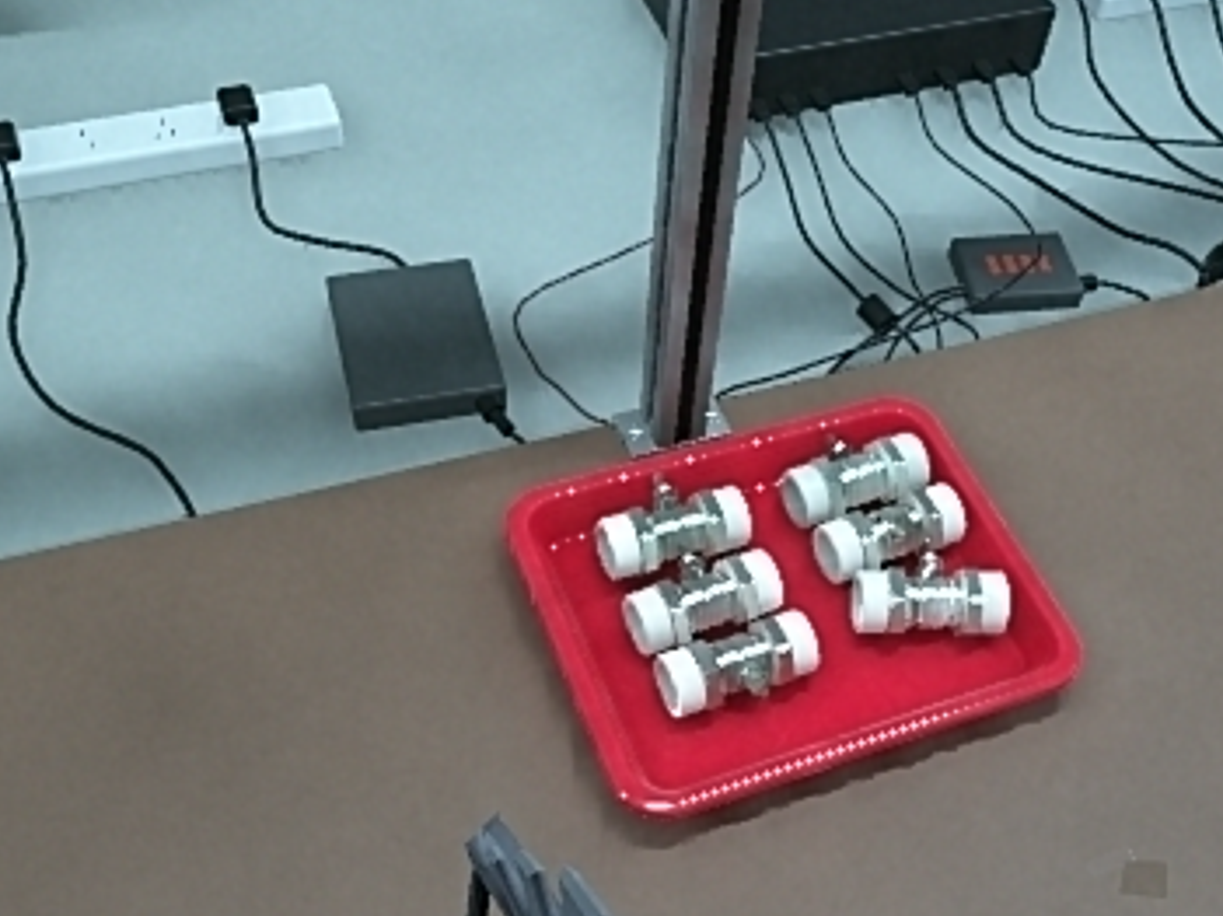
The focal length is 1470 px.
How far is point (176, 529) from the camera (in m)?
1.02
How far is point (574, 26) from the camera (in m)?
1.41
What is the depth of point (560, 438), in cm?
109.6
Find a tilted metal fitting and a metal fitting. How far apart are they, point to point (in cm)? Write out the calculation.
Tilted metal fitting: pixel (962, 603), depth ≈ 99.1 cm
Metal fitting: pixel (920, 522), depth ≈ 102.7 cm
Gap across the image ≈ 6.0 cm
Depth gap = 102.7 − 99.1 = 3.6 cm
Total distance = √(gap across the image² + depth gap²) = √(6.0² + 3.6²) = 7.0 cm
